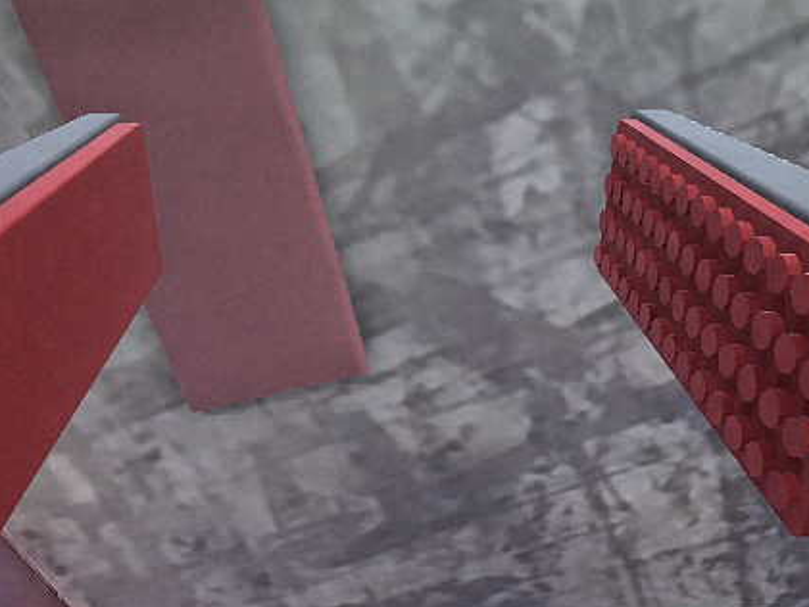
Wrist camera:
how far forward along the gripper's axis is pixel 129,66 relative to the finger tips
~12.0 cm
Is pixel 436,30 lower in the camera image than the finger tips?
no
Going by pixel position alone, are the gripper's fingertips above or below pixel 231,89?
below
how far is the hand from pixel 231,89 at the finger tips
~12.7 cm
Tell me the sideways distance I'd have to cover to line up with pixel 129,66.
6.9 cm left
